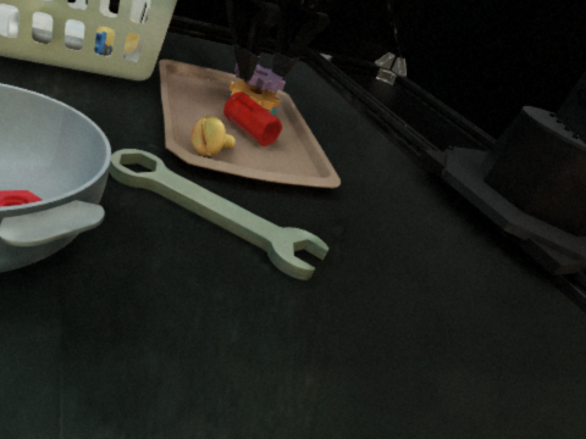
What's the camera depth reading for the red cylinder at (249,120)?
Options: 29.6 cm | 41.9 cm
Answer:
41.9 cm
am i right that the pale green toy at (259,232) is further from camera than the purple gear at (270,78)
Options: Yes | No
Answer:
No
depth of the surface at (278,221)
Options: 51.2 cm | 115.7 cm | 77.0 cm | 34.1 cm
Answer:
34.1 cm
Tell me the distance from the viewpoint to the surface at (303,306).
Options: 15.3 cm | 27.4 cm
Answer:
27.4 cm
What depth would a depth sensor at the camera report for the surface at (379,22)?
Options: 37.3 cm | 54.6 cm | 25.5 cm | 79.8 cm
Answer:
79.8 cm
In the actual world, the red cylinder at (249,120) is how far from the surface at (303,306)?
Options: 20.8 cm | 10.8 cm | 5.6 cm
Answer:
20.8 cm
